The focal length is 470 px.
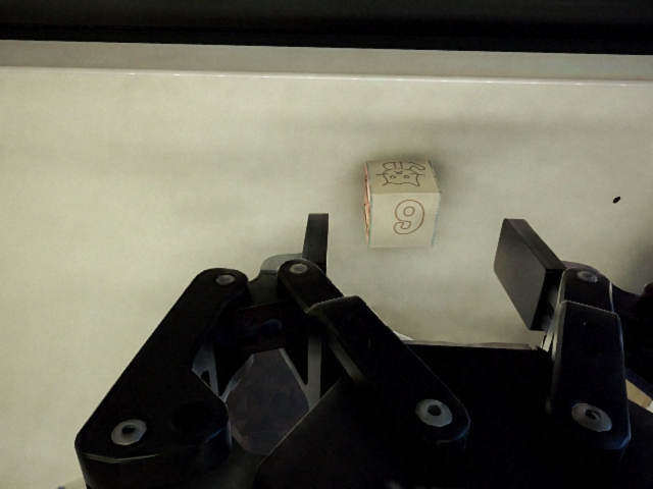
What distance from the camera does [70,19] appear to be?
0.233 m

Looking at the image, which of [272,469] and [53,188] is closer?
[272,469]

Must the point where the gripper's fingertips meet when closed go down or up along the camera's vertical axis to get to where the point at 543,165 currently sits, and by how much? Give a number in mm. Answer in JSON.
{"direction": "up", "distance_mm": 34}

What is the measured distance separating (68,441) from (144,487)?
1.216 feet

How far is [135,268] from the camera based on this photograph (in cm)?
25.9

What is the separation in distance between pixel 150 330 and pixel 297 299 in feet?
0.697

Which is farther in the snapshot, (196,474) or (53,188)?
(53,188)

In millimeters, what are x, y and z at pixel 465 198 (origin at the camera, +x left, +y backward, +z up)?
(-69, -231, 23)

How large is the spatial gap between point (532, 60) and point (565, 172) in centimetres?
5.5

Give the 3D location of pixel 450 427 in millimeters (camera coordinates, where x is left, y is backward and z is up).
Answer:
(-19, -73, -29)

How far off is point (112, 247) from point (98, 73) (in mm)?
94

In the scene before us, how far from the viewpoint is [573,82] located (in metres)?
0.195

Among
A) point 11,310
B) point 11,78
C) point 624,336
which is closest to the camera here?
point 624,336

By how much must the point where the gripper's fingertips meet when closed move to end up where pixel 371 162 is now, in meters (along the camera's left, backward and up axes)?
(0.010, -0.041, 0.035)

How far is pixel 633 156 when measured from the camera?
0.710ft

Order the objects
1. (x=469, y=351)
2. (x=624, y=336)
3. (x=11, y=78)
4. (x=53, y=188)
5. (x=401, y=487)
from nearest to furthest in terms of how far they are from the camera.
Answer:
(x=401, y=487)
(x=469, y=351)
(x=624, y=336)
(x=11, y=78)
(x=53, y=188)

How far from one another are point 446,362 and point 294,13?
7.81 inches

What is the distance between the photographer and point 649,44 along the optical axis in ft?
0.794

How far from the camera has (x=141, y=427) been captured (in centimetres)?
7.6

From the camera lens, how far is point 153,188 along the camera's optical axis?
22.7 centimetres

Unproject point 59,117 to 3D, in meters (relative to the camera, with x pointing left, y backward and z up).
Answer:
(0.117, -0.204, 0.056)

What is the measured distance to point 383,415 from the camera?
7.9 cm

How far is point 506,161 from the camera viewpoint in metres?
0.218

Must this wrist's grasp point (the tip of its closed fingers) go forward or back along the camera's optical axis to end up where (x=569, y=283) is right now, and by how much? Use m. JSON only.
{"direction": "back", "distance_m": 0.054}

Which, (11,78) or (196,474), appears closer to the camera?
(196,474)

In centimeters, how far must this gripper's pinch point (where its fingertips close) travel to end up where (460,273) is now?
10.1

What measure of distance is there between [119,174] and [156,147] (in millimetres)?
25
